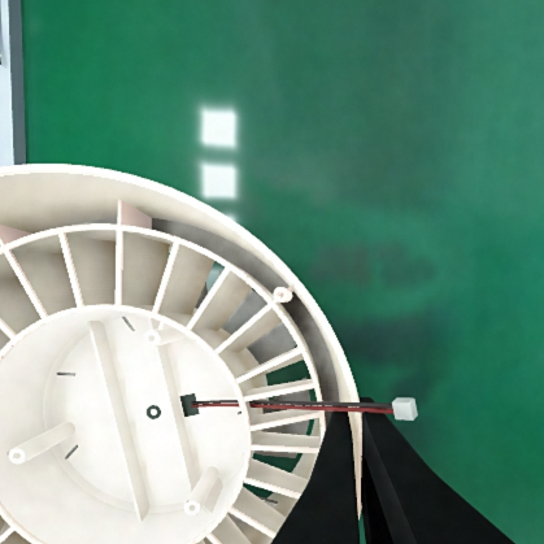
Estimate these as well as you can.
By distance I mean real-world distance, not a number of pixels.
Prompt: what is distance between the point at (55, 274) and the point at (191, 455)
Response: ~74mm.

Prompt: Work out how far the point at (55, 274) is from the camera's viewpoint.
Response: ~114mm.

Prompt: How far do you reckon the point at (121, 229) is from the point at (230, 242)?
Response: ~31mm.

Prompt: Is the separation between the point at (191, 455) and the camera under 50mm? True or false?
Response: False.

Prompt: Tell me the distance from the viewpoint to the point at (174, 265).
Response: ~101mm.

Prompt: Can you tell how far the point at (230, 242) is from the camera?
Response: ~115mm.

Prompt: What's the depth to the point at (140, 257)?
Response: ~110mm.

